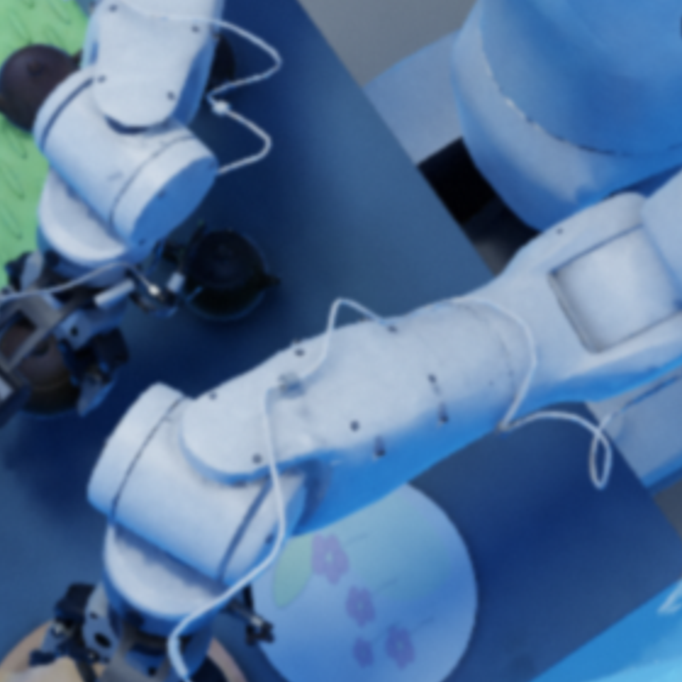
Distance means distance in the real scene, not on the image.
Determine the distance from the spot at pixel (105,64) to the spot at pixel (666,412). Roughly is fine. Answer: 93 cm
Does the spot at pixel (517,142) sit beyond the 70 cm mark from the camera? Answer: Yes
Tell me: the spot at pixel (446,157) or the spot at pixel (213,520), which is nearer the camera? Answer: The spot at pixel (213,520)
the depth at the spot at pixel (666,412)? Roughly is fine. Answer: 152 cm
